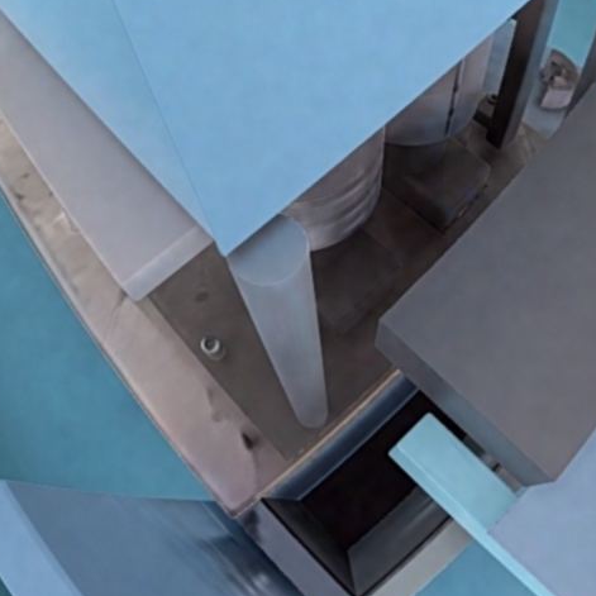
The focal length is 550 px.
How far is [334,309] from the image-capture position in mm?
456

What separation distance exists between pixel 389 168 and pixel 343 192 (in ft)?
0.55

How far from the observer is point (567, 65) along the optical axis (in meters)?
0.58

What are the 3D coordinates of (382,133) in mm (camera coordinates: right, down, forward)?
(55, -103, 334)

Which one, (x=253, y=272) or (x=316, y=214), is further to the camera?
(x=316, y=214)

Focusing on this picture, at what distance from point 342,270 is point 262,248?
298 mm

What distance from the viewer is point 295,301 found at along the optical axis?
189 mm

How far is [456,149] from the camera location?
0.50 meters

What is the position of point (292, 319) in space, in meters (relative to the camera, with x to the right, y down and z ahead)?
(-0.002, 0.008, 0.203)

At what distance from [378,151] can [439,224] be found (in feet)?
0.60

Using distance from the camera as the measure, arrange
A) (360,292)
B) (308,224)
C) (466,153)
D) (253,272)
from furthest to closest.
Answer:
(466,153)
(360,292)
(308,224)
(253,272)

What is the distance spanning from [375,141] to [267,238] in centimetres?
17.4

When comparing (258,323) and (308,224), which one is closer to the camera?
(258,323)

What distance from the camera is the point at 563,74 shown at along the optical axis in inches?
22.48

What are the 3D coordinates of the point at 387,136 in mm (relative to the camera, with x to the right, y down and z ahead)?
(72, -125, 413)

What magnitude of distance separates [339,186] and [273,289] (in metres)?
0.17

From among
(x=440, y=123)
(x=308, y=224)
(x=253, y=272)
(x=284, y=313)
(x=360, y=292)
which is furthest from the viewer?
(x=360, y=292)

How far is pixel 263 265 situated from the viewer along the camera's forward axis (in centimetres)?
17.2

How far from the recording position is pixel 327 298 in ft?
1.51

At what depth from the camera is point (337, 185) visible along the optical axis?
326 mm

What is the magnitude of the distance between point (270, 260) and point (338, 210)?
0.19 metres

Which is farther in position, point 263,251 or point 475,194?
point 475,194

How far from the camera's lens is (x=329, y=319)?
0.47 m
